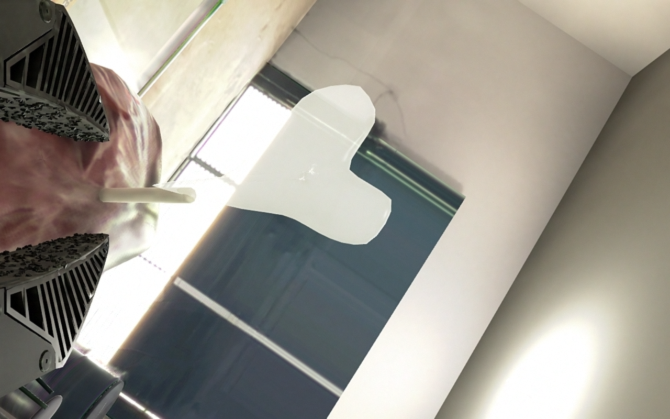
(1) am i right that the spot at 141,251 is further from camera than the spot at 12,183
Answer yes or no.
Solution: Yes
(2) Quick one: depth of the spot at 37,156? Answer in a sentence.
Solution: That's 8.8 in.
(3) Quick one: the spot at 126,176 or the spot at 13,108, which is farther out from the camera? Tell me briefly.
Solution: Looks like the spot at 126,176.
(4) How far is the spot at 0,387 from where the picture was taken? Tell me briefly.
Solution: Close to 5.1 in.
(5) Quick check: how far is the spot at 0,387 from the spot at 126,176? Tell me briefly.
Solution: roughly 5.9 in
